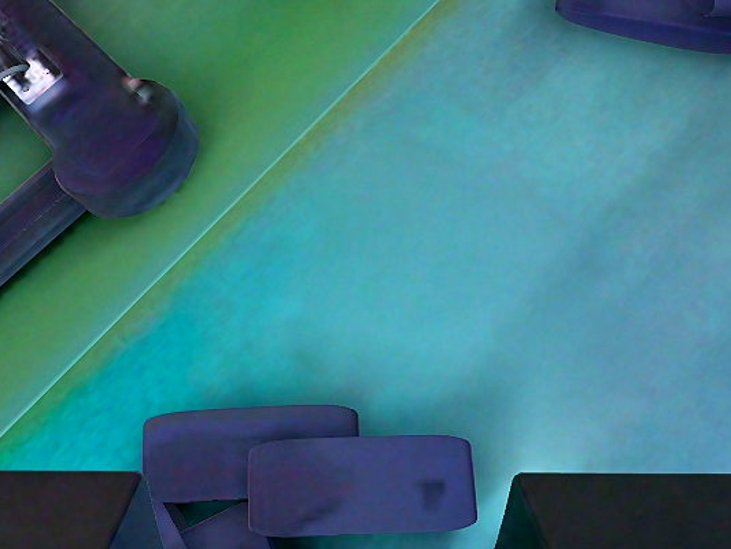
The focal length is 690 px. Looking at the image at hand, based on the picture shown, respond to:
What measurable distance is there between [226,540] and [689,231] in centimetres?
17.8

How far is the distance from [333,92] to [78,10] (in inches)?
5.14

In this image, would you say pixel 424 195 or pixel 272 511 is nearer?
pixel 272 511

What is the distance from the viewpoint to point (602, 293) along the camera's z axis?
0.750ft

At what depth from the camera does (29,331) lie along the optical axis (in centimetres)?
25.3

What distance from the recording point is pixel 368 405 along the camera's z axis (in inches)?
8.90

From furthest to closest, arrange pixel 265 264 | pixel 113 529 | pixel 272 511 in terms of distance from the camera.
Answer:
pixel 265 264, pixel 272 511, pixel 113 529

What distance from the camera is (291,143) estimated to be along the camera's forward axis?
0.265 meters

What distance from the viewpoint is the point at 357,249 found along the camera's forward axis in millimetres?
246

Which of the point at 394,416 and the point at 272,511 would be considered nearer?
the point at 272,511

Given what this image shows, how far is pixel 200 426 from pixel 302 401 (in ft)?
0.113

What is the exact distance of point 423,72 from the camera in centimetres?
26.8

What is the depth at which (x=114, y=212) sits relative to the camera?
257 millimetres

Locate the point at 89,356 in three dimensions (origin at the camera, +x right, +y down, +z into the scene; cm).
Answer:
(-10.0, 3.0, 24.6)

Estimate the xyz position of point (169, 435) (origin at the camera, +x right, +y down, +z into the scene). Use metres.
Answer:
(-0.061, 0.050, 0.213)

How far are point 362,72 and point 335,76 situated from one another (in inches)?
0.43

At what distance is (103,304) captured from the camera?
253 millimetres

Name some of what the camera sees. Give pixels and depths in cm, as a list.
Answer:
- black bracket assembly (10, 47): 27.2 cm
